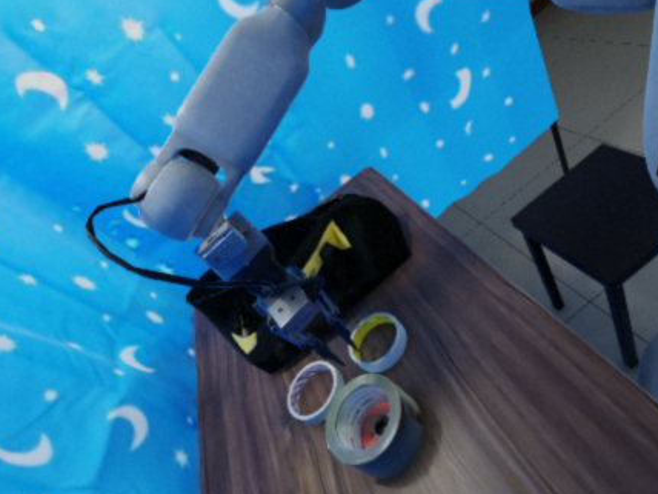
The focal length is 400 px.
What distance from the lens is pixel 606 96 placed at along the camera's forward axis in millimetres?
1707

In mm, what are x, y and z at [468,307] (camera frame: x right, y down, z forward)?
(218, 93, 589)

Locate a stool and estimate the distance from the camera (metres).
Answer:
(608, 185), 0.895 metres

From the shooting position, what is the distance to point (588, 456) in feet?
1.260

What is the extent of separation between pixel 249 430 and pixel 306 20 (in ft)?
2.065

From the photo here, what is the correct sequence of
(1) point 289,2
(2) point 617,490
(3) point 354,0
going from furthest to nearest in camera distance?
(3) point 354,0
(1) point 289,2
(2) point 617,490

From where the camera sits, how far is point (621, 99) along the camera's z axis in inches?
64.56

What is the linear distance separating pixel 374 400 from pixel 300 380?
16.3cm

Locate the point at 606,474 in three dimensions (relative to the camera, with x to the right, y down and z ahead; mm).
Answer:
(282, 231, 365)

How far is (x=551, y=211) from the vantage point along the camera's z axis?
0.948 m

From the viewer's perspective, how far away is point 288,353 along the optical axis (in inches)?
28.67

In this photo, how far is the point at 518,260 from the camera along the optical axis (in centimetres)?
144.7

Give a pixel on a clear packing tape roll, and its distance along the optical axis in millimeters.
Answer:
(351, 453), 486 millimeters

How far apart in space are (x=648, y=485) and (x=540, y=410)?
0.388 feet

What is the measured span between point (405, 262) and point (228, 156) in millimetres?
383

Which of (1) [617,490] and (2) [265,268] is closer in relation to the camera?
(1) [617,490]

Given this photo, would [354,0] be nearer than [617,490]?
No

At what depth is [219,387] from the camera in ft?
2.720

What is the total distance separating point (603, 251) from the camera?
80.0 centimetres

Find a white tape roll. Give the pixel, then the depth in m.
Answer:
(394, 357), 0.600 m
